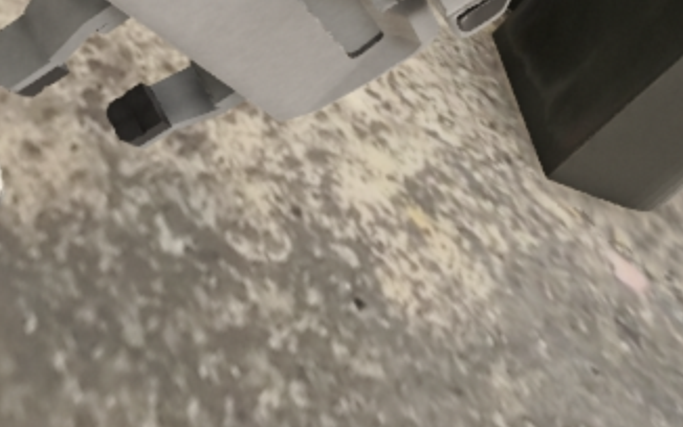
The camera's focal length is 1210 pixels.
Between the surface at (x=568, y=107) and the surface at (x=166, y=19), which is further from where the shot was taken?

surface at (x=568, y=107)

how much farther is the surface at (x=608, y=124) compared to the surface at (x=122, y=128)
(Unit: inches) Number only.

12.7

Range to the surface at (x=340, y=26) (inches)? Number only.

16.8

The surface at (x=673, y=178) is how far from the camera (inches)? Number only.

32.2

